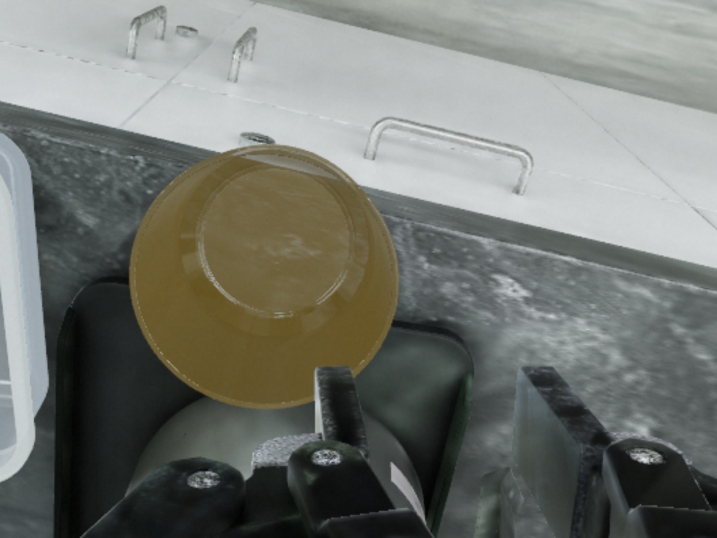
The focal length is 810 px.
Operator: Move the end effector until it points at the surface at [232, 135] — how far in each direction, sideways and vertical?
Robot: left: 63 mm, up: 18 mm
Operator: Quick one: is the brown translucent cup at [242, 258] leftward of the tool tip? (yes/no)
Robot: yes
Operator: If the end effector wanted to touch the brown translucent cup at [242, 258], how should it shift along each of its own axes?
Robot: left: 52 mm, down: 30 mm, forward: 237 mm
